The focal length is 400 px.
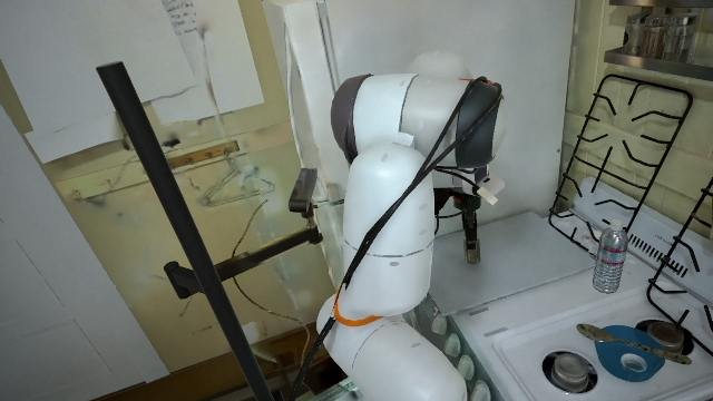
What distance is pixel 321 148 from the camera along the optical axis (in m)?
1.012

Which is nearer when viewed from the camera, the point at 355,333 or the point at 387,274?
the point at 387,274

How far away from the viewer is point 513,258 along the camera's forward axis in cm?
111.1

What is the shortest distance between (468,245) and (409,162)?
0.687 m

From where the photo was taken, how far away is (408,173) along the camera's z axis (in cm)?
41.7

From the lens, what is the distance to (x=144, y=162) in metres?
0.586

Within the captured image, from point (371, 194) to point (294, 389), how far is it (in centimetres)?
30.6

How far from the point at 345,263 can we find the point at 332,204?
2.064ft

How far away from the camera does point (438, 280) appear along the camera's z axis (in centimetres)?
108.9

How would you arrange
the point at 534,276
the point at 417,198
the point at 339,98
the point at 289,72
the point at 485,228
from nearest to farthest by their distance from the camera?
the point at 417,198, the point at 339,98, the point at 289,72, the point at 534,276, the point at 485,228

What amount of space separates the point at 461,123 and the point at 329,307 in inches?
12.78

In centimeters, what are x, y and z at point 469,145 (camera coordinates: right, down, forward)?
(12.4, -6.1, 44.2)

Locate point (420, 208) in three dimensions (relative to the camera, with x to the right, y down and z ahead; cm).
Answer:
(6.8, 0.9, 43.0)

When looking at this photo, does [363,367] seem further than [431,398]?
Yes

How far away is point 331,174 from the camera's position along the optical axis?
3.449 feet

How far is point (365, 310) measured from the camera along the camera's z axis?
1.566ft

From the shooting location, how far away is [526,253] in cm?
112.2
